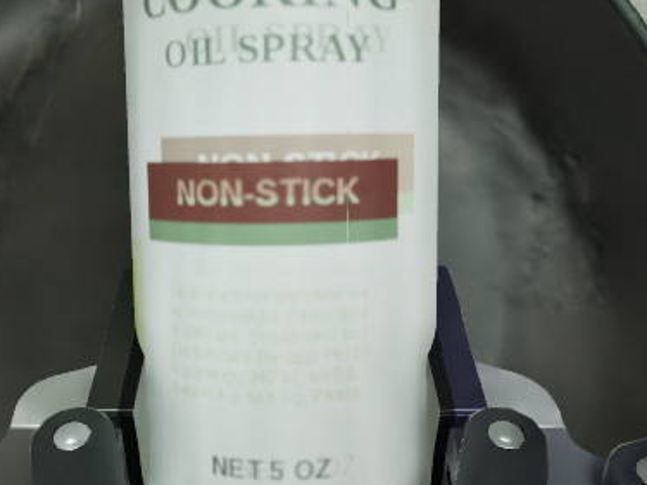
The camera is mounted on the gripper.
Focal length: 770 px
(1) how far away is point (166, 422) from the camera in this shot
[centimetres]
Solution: about 12.0 cm
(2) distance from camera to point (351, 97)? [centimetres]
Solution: about 11.0 cm
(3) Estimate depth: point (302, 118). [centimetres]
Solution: about 10.8 cm
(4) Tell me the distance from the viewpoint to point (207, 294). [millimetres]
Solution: about 113 mm
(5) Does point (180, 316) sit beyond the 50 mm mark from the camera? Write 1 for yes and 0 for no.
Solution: 1
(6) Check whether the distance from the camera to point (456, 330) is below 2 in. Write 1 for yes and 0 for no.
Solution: 0
